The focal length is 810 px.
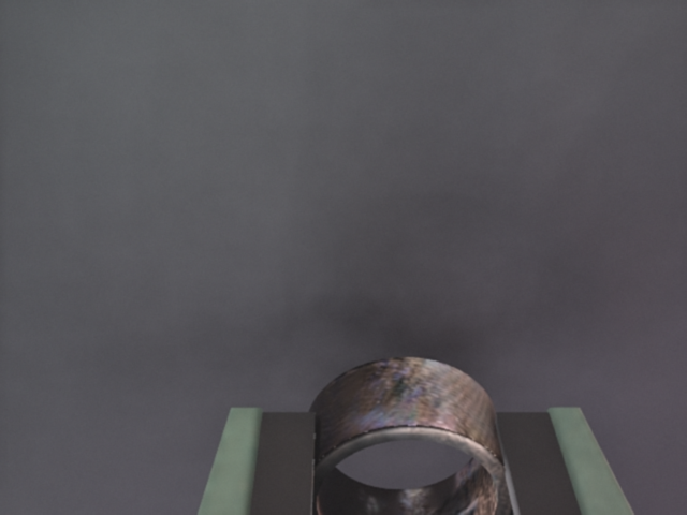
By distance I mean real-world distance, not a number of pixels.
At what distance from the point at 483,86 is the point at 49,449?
0.340 feet

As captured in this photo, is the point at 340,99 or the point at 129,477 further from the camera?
the point at 129,477

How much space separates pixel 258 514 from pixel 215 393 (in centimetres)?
4.8

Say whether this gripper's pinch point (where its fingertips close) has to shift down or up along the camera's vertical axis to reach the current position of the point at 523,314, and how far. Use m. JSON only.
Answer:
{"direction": "up", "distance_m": 0.022}

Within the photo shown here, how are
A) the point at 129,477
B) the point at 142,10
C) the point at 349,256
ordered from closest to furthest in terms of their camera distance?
the point at 142,10, the point at 349,256, the point at 129,477

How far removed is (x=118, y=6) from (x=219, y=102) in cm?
1.9

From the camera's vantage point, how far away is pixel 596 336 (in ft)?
0.452

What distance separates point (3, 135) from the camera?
11.9cm

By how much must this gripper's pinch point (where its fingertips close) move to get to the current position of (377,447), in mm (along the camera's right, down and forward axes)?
(-2, 4, 32)

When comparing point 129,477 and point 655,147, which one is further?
point 129,477

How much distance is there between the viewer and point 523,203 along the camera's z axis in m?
0.125

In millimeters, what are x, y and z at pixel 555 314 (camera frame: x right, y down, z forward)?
(36, 10, 135)

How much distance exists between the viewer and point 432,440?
105mm

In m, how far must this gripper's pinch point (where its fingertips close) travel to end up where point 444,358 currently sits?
0.027

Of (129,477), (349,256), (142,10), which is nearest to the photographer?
(142,10)

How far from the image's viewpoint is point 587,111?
4.60 inches

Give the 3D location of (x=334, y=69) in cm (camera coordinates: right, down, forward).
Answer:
(-0.1, -2.7, 11.4)

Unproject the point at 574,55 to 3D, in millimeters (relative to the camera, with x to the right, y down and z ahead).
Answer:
(32, -28, 112)

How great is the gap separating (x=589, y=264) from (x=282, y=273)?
0.163 feet

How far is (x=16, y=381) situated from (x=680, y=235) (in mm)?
115

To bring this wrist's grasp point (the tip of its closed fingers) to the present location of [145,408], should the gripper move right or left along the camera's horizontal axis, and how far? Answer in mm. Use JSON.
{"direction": "left", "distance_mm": 45}

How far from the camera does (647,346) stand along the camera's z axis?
0.139 m

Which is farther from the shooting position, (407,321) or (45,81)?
(407,321)

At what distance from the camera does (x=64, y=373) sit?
14.3 cm

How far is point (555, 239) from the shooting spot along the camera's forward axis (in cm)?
12.8

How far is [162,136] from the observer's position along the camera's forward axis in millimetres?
119

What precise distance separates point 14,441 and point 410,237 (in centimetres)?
8.5
